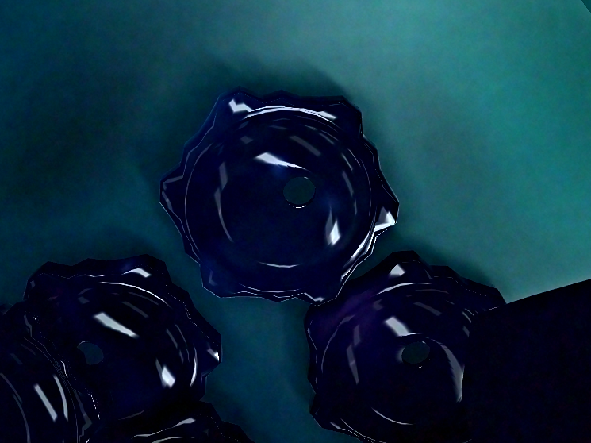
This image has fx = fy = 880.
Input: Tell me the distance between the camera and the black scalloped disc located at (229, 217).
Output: 6.9in
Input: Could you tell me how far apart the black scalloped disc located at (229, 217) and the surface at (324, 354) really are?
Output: 1.5in
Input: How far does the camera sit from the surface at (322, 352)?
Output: 7.5in
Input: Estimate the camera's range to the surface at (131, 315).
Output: 7.2in
